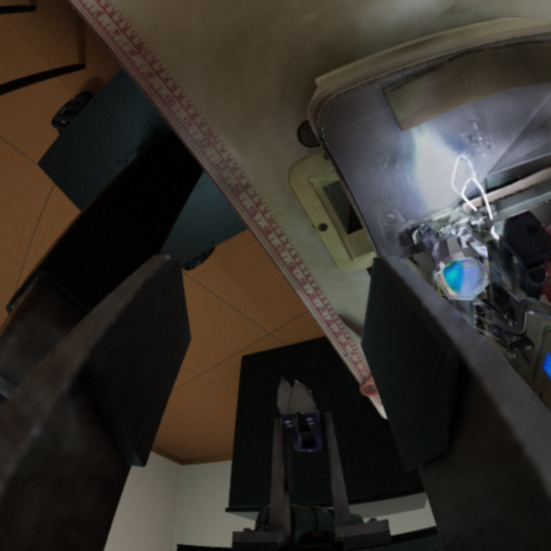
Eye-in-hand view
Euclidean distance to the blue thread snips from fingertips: 8 cm
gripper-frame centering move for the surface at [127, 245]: left: 21 cm and down: 8 cm
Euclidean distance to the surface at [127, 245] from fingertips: 41 cm
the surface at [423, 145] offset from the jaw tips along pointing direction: 10 cm
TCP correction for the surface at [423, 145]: right: 8 cm and up: 4 cm
